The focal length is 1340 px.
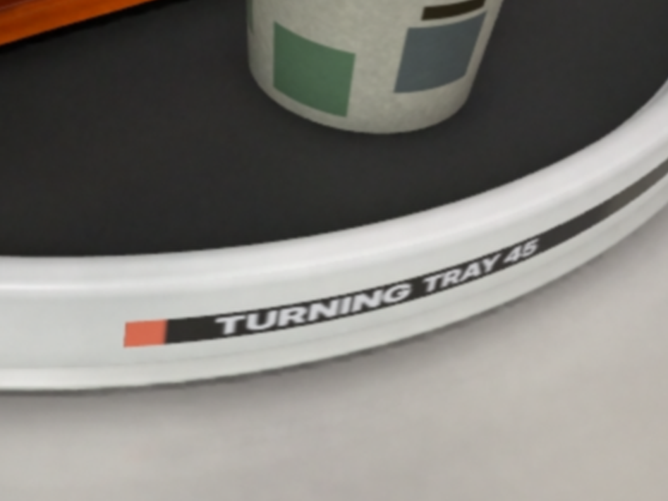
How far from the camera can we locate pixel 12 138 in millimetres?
315

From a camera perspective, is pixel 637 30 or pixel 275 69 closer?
pixel 275 69

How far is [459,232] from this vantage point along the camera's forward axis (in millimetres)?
291

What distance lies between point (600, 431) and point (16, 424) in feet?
0.410

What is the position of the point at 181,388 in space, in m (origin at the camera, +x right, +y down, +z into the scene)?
(-0.033, 0.030, 0.288)

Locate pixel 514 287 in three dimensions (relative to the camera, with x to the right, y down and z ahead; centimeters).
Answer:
(4.2, 0.9, 31.3)

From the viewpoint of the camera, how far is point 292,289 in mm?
278

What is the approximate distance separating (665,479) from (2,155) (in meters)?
0.165

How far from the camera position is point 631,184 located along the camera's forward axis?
12.88 inches

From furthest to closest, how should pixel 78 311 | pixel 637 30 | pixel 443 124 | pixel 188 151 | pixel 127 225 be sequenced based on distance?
1. pixel 637 30
2. pixel 443 124
3. pixel 188 151
4. pixel 127 225
5. pixel 78 311

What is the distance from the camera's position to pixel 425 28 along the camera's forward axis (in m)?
0.312

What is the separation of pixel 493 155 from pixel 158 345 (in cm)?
10.4

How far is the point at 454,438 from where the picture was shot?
287 mm

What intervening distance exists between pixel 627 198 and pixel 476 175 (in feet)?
0.126

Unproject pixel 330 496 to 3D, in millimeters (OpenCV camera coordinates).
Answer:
(-1, 50, 271)

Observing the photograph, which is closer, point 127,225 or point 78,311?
point 78,311

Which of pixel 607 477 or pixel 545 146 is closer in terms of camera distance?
pixel 607 477

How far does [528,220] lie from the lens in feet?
0.990

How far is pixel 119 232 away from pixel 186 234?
1.5 centimetres

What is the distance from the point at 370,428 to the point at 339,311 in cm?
2.6

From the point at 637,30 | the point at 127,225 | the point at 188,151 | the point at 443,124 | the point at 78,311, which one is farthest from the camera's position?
the point at 637,30

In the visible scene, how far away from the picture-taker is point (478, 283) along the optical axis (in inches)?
12.04

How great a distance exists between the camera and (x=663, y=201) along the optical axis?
1.138 feet
